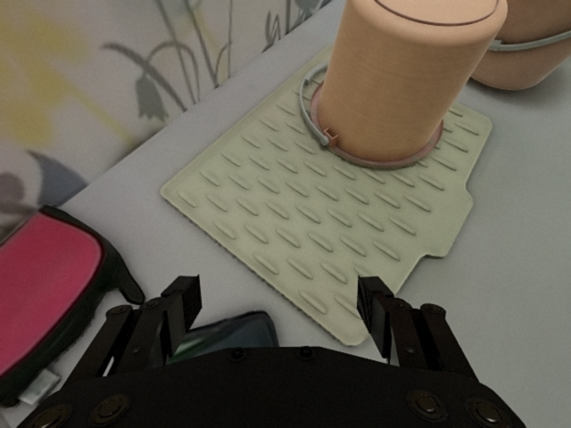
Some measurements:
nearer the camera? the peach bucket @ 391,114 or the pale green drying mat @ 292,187 The peach bucket
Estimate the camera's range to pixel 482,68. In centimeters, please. 39.7 cm
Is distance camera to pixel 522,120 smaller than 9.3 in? Nope
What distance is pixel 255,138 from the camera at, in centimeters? 36.2 cm
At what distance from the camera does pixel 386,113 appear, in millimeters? 278 mm
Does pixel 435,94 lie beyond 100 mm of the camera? Yep
